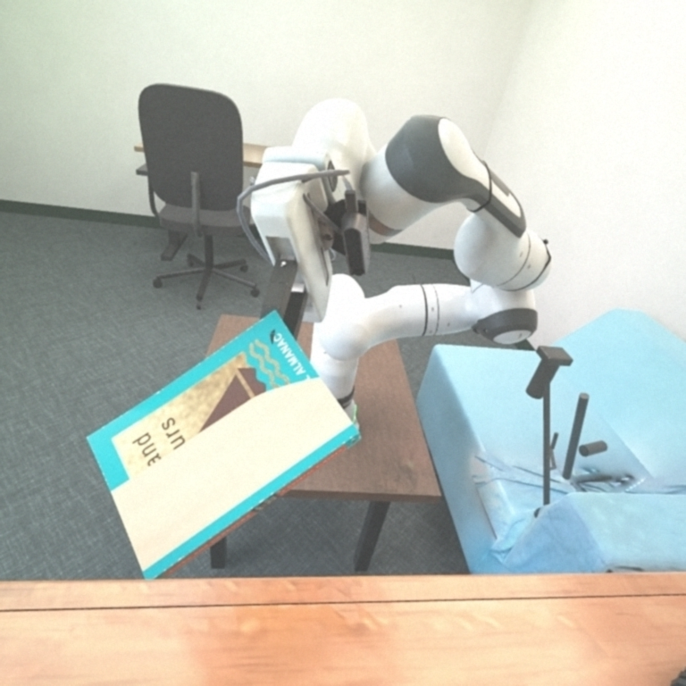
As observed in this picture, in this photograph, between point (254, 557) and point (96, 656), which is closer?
point (96, 656)

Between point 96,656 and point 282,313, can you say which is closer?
point 96,656

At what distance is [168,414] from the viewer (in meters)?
0.361

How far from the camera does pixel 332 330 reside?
77.2 cm

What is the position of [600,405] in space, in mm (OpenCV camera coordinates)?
(878, 215, 1396)

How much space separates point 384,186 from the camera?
47.1 cm

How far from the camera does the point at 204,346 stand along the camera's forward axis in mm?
2112

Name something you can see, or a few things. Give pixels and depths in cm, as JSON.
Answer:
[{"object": "paperback book", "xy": [243, 405], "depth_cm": 36.0}]

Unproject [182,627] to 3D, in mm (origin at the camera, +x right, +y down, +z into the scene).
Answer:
(-72, 127, 183)

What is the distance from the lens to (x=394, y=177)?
456mm

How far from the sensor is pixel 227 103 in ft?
5.996

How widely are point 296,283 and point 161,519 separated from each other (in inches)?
10.11

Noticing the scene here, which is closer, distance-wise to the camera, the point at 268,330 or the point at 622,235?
the point at 268,330

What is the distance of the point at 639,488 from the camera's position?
45.41 inches

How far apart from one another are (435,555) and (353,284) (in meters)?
0.991

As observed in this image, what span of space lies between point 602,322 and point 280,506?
1.401 metres

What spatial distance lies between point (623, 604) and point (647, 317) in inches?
67.10

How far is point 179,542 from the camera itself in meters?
0.319
